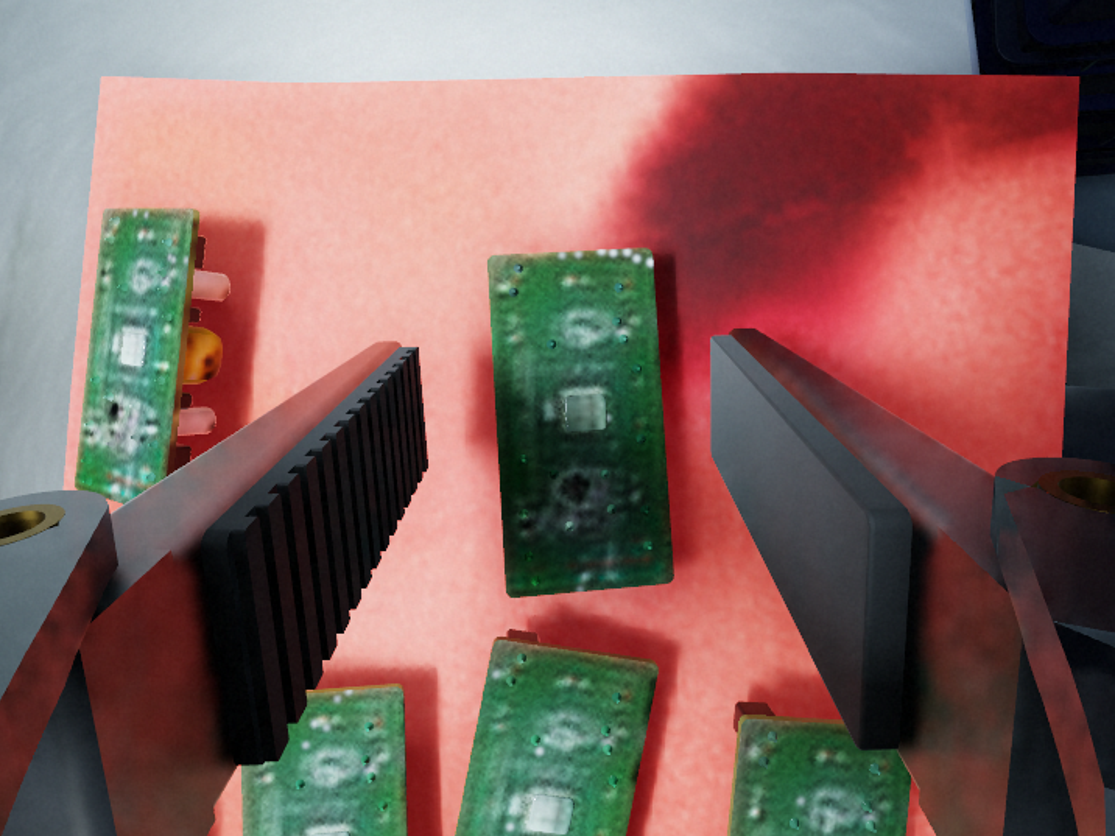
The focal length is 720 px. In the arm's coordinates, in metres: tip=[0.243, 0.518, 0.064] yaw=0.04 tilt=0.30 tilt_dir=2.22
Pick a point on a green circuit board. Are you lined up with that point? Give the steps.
Green circuit board: at (564, 355)
Where the gripper would land: (571, 396)
Gap right in the image ≈ -0.002 m
Gap up in the image ≈ 0.007 m
Image right, in the arm's axes = (cos(yaw), sin(yaw)) = (cos(0.04), sin(0.04)) = (0.999, 0.040)
Image up, in the arm's axes = (-sin(yaw), cos(yaw)) = (-0.040, 0.999)
Move = gap right * image right + gap up * image up = -0.002 * (0.999, 0.040) + 0.007 * (-0.040, 0.999) = (-0.002, 0.007) m
Target = tip + move = (0.243, 0.518) + (-0.002, 0.007) = (0.241, 0.525) m
Length of the move = sqrt((-0.002)^2 + 0.007^2) = 0.007 m
Lined up (within 0.02 m)? 0.007 < 0.02, so yes
